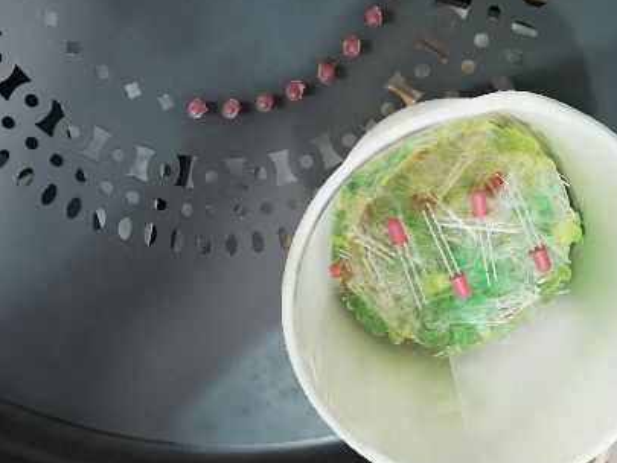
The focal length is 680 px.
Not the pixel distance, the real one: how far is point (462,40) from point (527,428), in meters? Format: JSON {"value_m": 0.133}
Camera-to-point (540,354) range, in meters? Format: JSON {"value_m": 0.226}
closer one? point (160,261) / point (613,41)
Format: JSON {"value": "point (613,41)"}
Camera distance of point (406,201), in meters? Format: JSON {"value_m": 0.226}
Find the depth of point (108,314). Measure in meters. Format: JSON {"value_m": 0.281}
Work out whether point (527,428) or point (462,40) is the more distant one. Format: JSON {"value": "point (462,40)"}
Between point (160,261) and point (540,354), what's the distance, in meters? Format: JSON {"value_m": 0.147}
